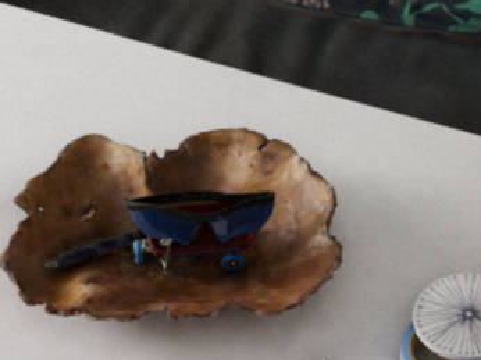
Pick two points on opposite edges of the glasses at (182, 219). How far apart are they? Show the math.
Real span ≈ 12.3 cm
Opposite edges: (133, 220), (268, 218)
Span in the image = √((268 - 133)² + (220 - 218)²) = 135 px
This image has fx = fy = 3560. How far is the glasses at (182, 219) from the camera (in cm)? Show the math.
Depth = focal length × real span / span in the image = 3560 × 12.3 / 135 = 324.4 cm
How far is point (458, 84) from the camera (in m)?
3.783
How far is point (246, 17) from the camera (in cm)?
384.2
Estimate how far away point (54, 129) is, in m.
3.430
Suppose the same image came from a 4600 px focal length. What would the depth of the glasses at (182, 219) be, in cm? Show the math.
Depth = focal length × real span / span in the image = 4600 × 12.3 / 135 = 419.1 cm
